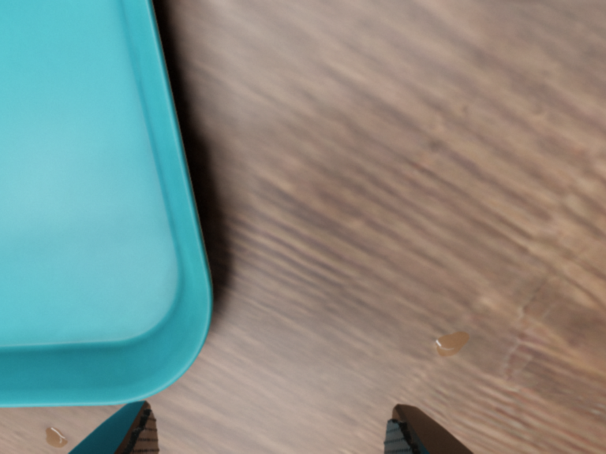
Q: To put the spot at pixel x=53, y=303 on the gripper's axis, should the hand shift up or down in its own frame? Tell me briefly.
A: You'd move down.
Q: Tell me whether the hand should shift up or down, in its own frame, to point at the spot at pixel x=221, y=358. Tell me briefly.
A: You'd move down.
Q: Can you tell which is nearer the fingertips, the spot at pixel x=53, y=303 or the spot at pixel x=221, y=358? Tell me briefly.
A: The spot at pixel x=221, y=358 — that one's closer.
